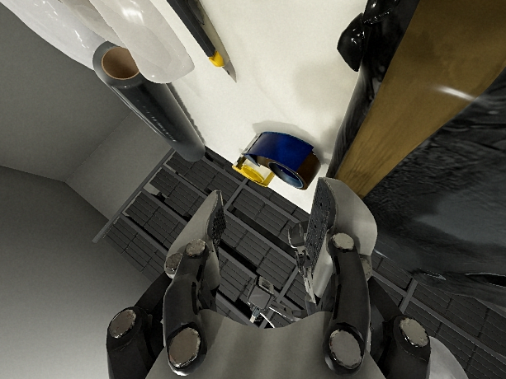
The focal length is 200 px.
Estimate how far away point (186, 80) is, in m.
0.411
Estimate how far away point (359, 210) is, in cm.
8.1
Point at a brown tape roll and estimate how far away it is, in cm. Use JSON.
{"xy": [305, 172], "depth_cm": 32.3}
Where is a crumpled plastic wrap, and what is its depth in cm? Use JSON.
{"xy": [132, 17], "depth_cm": 26.0}
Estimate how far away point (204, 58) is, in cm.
29.9
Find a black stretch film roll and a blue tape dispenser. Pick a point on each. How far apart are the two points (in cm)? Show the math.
Black stretch film roll: at (106, 60), depth ≈ 39.8 cm
Blue tape dispenser: at (297, 151), depth ≈ 32.1 cm
Difference in the image plane ≈ 42.5 cm
Depth difference = 39.8 − 32.1 = 7.7 cm
Straight-line distance = √(difference in the image plane² + depth difference²) = √(42.5² + 7.7²) = 43.2 cm
